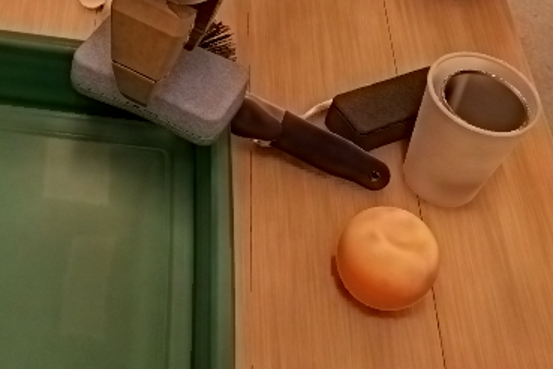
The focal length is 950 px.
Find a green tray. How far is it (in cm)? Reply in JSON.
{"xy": [3, 242], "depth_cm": 69.6}
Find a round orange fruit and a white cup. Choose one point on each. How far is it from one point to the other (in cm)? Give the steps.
Round orange fruit: pixel (405, 260), depth ~ 67.9 cm
White cup: pixel (457, 155), depth ~ 74.9 cm
Difference in the image plane ~ 9.2 cm
Depth difference = 74.9 - 67.9 = 7.0 cm
Distance = sqrt(difference in the image plane**2 + depth difference**2) = sqrt(9.2**2 + 7.0**2) = 11.6 cm
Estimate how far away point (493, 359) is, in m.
0.711
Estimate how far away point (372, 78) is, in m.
0.906
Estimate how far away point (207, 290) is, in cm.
63.6
